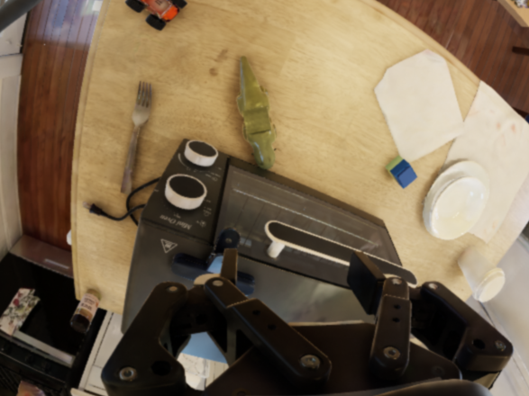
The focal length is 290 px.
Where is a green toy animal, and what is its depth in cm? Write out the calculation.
Pixel: (255, 133)
Edge pixels: (241, 115), (270, 109)
Size in pixels = sqrt((270 - 241)^2 + (115 - 109)^2) = 30 px
Actual size: about 3.7 cm
Distance from the camera = focal length * actual size / size in pixels = 290 * 3.7 / 30 = 35.8 cm
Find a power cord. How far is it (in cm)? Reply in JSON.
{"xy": [98, 212], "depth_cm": 46.1}
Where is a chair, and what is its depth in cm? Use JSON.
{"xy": [516, 50], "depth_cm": 89.3}
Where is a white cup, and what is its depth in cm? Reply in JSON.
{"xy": [470, 264], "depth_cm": 49.8}
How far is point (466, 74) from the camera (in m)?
0.34
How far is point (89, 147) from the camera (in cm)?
41.4
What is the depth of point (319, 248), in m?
0.26
